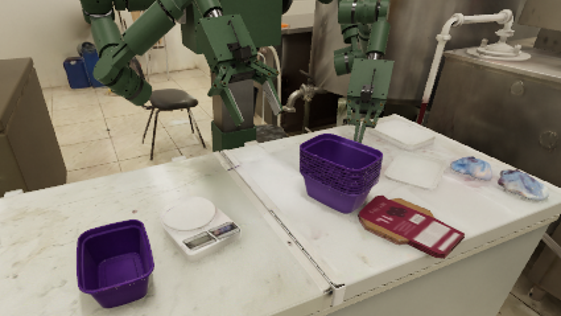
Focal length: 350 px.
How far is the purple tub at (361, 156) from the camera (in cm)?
80.1
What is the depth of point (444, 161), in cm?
99.4
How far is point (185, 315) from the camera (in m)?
0.592
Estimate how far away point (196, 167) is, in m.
1.016
